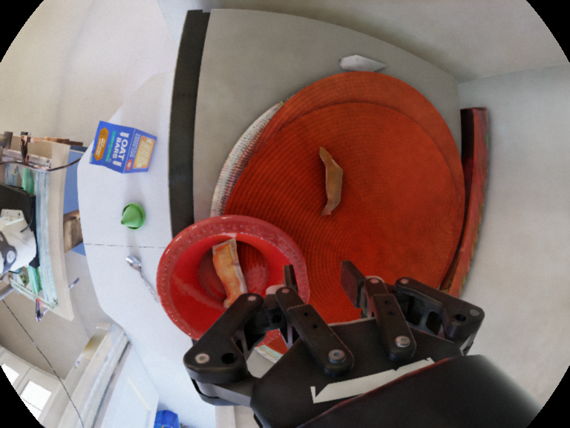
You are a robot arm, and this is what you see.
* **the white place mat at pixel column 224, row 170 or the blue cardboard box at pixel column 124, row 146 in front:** The white place mat
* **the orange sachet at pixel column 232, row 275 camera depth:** 225 mm
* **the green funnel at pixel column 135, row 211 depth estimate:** 457 mm
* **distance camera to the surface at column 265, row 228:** 186 mm
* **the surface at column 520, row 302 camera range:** 202 mm
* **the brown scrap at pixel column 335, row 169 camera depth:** 219 mm
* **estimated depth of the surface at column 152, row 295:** 527 mm
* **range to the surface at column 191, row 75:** 199 mm
